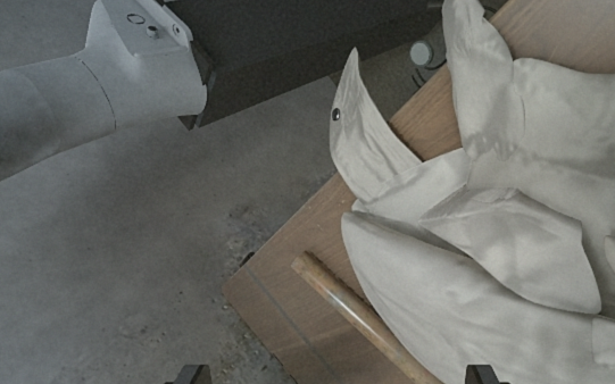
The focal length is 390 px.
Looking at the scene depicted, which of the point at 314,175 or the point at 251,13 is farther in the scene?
the point at 314,175

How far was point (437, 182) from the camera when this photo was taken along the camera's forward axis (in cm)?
41.1

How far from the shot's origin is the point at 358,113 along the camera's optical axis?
18.33 inches

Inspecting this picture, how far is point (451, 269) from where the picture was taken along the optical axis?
36.6 centimetres

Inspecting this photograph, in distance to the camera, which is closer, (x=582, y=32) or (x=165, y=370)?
(x=582, y=32)

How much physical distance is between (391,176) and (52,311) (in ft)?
2.705

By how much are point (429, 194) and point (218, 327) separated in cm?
77.2

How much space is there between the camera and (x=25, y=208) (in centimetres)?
96.5

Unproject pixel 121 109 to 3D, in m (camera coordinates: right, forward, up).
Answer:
(-0.251, 0.580, 0.111)

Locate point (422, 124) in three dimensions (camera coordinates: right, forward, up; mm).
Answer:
(124, 409, 72)

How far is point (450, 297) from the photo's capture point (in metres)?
0.360

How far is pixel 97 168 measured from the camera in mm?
1069

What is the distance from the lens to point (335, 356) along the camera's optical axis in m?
0.795

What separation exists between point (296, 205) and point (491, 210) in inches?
38.56

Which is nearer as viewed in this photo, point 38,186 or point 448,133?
point 448,133

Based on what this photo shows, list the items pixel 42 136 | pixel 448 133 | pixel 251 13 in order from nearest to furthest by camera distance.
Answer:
1. pixel 448 133
2. pixel 42 136
3. pixel 251 13

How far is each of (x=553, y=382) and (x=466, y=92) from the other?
0.915 feet

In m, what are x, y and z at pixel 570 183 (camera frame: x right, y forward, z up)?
(0.210, 0.290, 0.007)

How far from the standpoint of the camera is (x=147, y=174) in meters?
1.116

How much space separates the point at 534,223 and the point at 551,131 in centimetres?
7.5

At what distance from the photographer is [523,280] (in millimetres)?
321

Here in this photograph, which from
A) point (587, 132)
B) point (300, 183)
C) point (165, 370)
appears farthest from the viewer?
point (300, 183)

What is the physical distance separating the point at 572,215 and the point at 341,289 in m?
0.397
